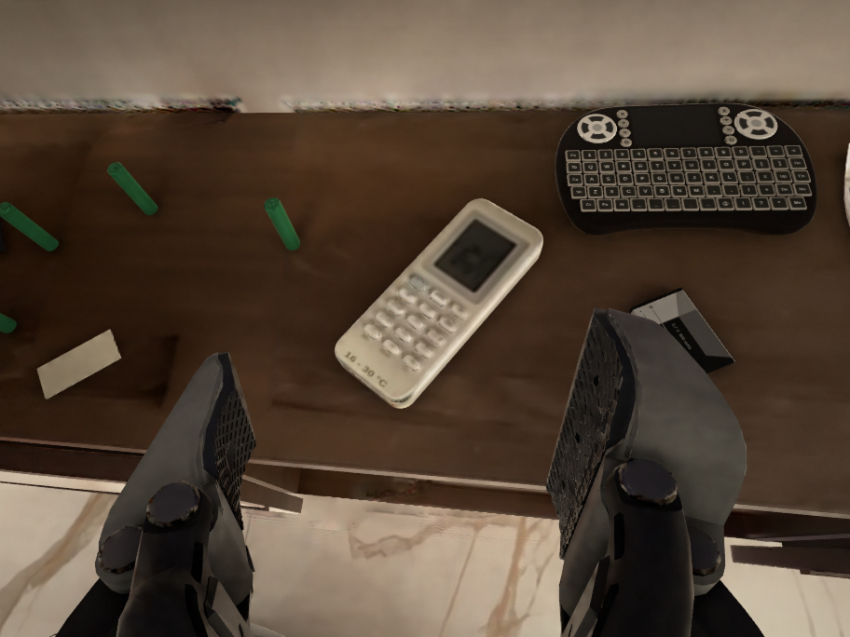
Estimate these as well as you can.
From where this photo was taken, how far away is the black mini keyboard remote at (630, 177)? Roughly is fine.

31 cm or so.

From where this photo was taken, how far away is the white air conditioner remote at (416, 350)? Roughly is fine.

28 cm or so.

How long does the white air conditioner remote at (416, 350) measure from end to end? Roughly is fine.

14 cm end to end.

To pick up the white air conditioner remote at (416, 350), how wide is it across? Roughly is fine.

Just about 6 cm.

If you measured the black mini keyboard remote at (630, 177) with a tape, what would you get along its longest side? Roughly is fine.

I'd say 15 cm.

